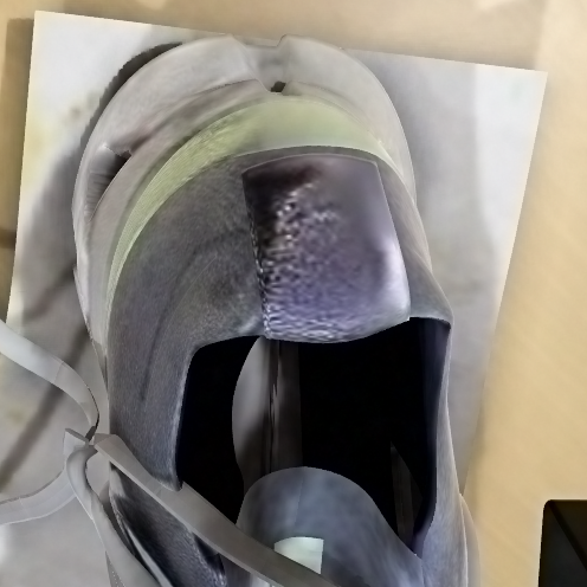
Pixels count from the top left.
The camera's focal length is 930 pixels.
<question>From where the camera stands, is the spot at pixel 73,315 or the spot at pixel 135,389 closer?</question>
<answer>spot at pixel 135,389</answer>
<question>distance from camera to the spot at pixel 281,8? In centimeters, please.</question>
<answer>24.5</answer>
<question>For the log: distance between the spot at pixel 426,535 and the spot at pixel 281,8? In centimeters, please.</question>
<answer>14.0</answer>
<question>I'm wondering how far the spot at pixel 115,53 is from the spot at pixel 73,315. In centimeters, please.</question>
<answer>7.0</answer>
